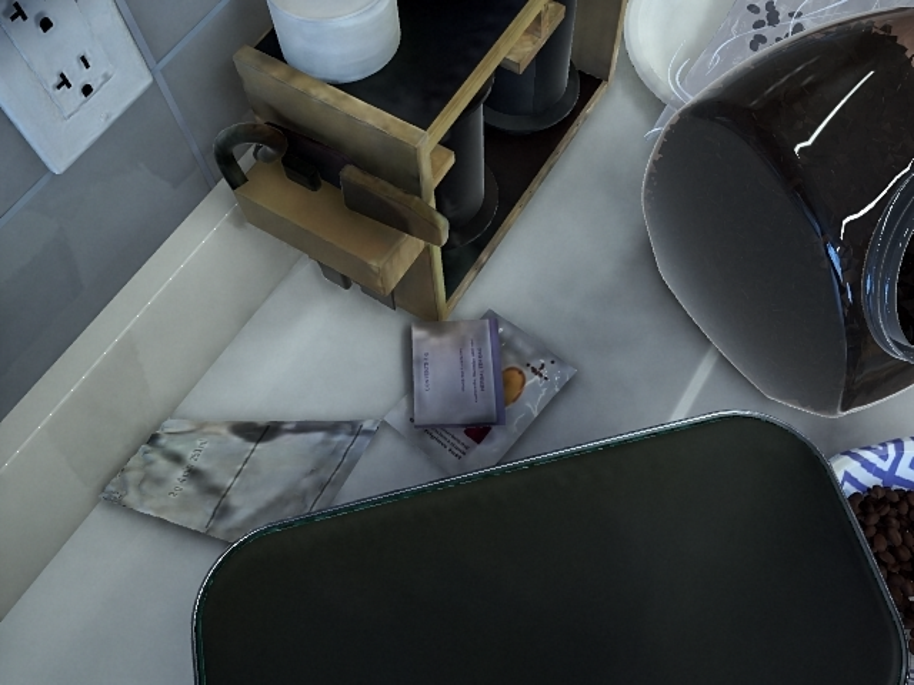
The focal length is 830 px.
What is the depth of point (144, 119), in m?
0.435
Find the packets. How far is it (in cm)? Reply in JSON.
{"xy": [541, 383], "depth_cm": 55.5}
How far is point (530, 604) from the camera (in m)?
0.291
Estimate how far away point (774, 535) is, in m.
0.298
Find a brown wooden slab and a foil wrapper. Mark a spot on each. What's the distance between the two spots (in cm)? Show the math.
Brown wooden slab: pixel (430, 230), depth: about 41.3 cm
Foil wrapper: pixel (217, 474), depth: about 53.3 cm
Offset in the image plane: about 20.0 cm
Depth offset = 53.3 - 41.3 = 12.0 cm
Total distance = sqrt(offset in the image plane^2 + depth offset^2) = sqrt(20.0^2 + 12.0^2) = 23.3 cm
